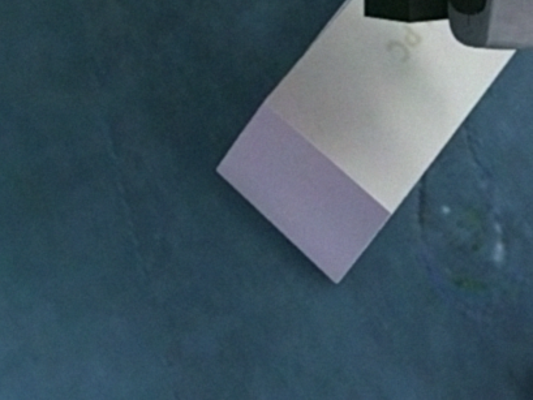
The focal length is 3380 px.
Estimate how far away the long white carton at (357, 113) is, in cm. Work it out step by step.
Actual size ≈ 5.9 cm
Opposite edges: (294, 65), (427, 167)
Size in the image = √((427 − 294)² + (167 − 65)²) = 168 px
Depth = focal length × actual size / size in the image = 3380 × 5.9 / 168 = 118.7 cm
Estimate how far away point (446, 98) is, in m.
1.206
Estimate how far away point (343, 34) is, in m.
1.202
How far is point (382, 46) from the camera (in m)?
1.207
